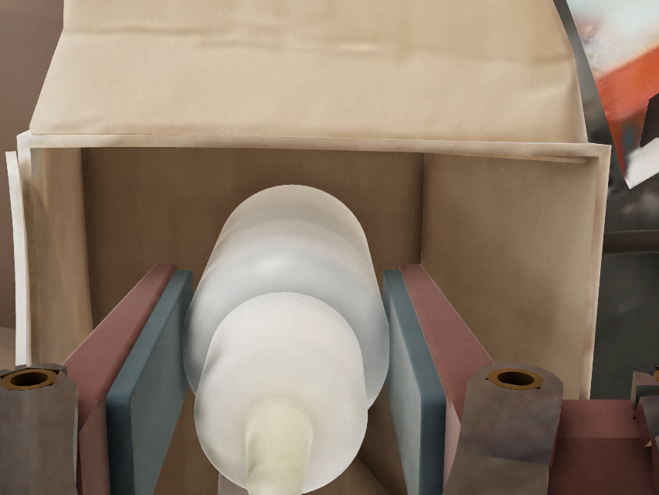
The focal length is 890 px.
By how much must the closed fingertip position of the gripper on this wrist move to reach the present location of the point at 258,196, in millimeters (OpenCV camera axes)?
(-8, -25, 34)

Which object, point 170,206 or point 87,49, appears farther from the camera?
point 170,206

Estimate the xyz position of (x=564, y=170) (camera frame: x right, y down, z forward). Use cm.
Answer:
(4.3, -1.4, 16.2)

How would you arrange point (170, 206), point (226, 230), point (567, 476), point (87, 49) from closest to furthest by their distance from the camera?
point (567, 476)
point (87, 49)
point (226, 230)
point (170, 206)

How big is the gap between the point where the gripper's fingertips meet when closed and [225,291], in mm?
24

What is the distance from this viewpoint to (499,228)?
0.20 m

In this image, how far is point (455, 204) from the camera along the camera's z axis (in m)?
0.23

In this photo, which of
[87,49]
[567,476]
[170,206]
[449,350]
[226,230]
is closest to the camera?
[567,476]

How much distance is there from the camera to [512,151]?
0.487 feet

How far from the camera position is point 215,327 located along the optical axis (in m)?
0.15

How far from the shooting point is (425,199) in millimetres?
252

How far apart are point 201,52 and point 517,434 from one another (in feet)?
0.30

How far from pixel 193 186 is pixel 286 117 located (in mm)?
107

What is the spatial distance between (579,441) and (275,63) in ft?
0.28

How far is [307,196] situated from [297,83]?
0.05 metres

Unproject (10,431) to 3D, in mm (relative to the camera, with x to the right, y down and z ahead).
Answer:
(-31, 18, 84)

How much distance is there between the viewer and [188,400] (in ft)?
0.88

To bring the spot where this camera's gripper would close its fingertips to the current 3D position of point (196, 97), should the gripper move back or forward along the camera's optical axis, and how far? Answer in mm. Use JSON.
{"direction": "back", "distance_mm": 19}

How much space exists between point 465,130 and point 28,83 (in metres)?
0.91

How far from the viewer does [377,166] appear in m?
0.25

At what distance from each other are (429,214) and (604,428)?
6.06 inches

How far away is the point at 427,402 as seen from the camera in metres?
0.11

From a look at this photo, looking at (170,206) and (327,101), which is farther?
(170,206)

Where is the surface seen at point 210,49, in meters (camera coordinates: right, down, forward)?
(-0.020, -0.033, 0.150)

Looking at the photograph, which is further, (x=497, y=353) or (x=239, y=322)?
(x=497, y=353)

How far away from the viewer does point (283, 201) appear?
0.612 ft

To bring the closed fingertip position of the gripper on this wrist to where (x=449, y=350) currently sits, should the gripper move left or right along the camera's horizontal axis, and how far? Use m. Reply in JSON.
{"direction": "right", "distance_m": 0.024}
